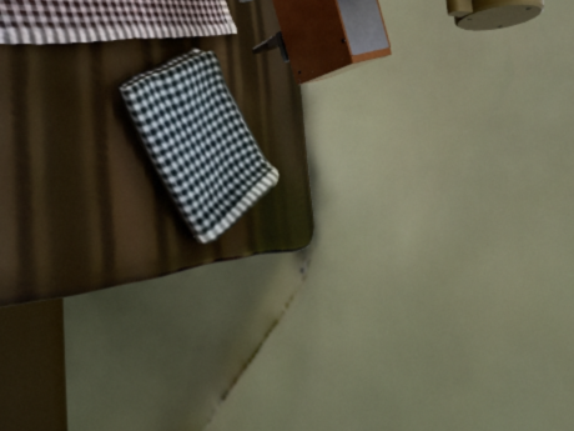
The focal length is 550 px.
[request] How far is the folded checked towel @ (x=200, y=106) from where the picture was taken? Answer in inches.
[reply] approximately 20.7 inches
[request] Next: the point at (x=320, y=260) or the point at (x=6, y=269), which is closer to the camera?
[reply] the point at (x=6, y=269)
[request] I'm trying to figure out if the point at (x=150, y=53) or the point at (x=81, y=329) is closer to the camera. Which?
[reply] the point at (x=150, y=53)
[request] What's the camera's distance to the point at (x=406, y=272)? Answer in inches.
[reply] approximately 26.2 inches
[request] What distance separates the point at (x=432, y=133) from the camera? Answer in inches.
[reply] approximately 25.4 inches
